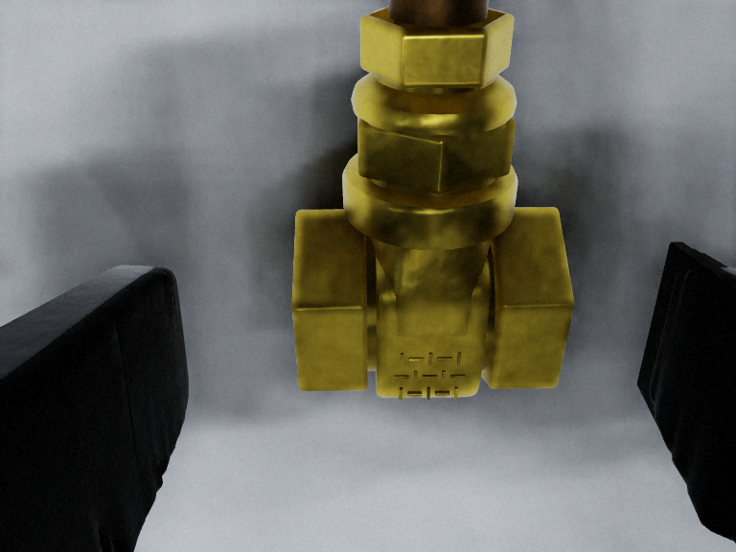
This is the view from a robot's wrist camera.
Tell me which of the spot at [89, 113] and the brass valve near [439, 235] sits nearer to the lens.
the brass valve near [439, 235]
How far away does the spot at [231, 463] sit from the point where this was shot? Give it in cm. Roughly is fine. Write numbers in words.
eleven centimetres
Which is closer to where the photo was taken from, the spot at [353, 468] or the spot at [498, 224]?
the spot at [498, 224]
